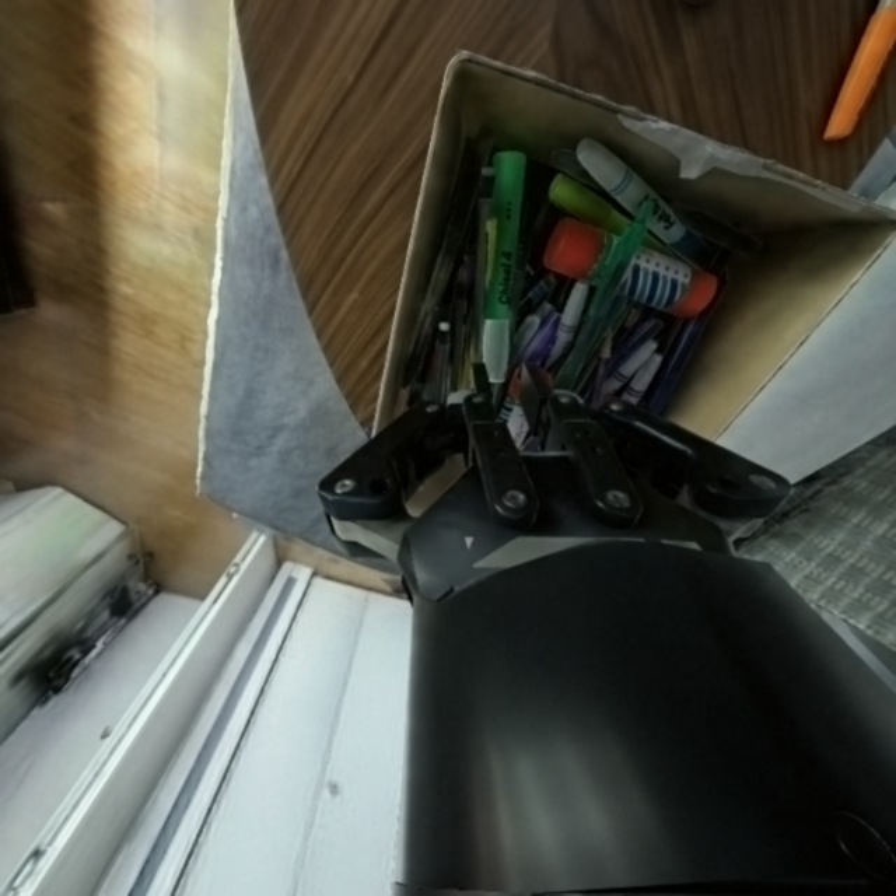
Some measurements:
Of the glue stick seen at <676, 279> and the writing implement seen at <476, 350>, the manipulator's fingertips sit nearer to the writing implement.
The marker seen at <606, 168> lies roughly 0.103 m from the fingertips.
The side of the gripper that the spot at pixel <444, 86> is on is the left.
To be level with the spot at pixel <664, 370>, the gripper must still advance 0.050 m.
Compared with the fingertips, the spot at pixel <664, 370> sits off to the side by 0.121 m right.
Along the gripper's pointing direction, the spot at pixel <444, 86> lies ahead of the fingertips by 0.017 m.
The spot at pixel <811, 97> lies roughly 0.253 m from the fingertips.
